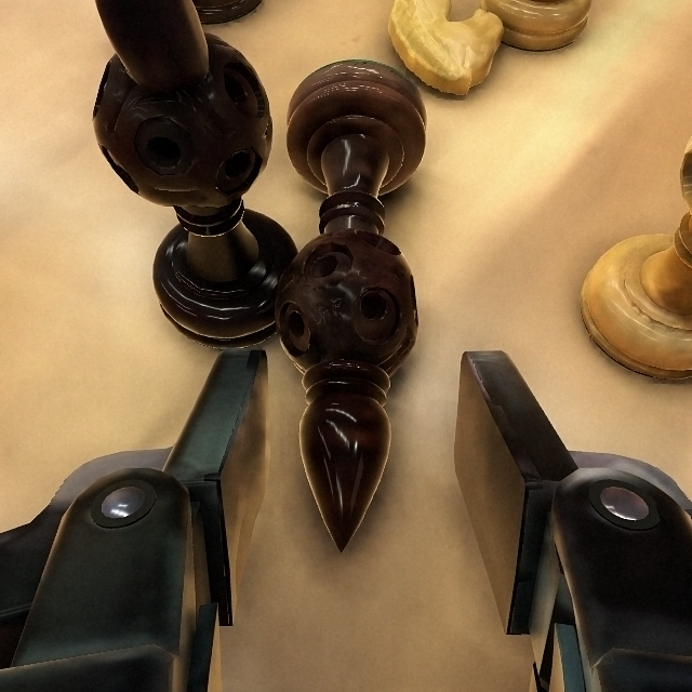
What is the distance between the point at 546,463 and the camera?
7.4 centimetres

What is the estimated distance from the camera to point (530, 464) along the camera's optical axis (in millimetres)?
74

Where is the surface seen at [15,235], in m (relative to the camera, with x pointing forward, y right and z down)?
(0.149, -0.073, -0.025)

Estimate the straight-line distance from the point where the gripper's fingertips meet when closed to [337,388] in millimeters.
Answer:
5

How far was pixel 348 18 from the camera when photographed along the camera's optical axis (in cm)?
18.5

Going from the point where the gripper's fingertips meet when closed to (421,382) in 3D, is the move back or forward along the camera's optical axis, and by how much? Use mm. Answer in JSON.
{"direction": "forward", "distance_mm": 23}

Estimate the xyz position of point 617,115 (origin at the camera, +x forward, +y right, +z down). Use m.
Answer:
(0.167, 0.068, -0.058)

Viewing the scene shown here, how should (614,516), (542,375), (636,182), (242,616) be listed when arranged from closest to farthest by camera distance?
(614,516) → (242,616) → (542,375) → (636,182)

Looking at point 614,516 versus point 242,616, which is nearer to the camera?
point 614,516

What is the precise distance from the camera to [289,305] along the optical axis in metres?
0.119

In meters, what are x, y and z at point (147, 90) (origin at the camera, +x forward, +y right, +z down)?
(0.087, -0.026, -0.033)

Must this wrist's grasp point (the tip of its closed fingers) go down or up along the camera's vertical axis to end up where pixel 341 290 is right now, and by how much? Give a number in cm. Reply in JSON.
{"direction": "up", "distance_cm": 1.8}

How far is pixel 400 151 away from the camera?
5.44 inches

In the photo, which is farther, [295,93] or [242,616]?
[295,93]

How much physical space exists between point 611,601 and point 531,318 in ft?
0.306

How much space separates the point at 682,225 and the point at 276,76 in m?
0.108

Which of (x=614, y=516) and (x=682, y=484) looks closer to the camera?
(x=614, y=516)

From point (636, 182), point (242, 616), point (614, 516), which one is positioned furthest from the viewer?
point (636, 182)

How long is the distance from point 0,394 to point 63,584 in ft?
0.297

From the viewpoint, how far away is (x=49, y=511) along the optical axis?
7.0cm

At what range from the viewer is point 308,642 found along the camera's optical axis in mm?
109

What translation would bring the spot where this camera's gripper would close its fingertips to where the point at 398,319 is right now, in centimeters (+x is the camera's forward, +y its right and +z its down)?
(0.7, 0.6, -1.4)

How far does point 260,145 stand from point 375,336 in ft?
0.122

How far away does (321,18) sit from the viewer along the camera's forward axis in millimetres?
185

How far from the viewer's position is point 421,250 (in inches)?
5.80

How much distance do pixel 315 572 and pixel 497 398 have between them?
49mm
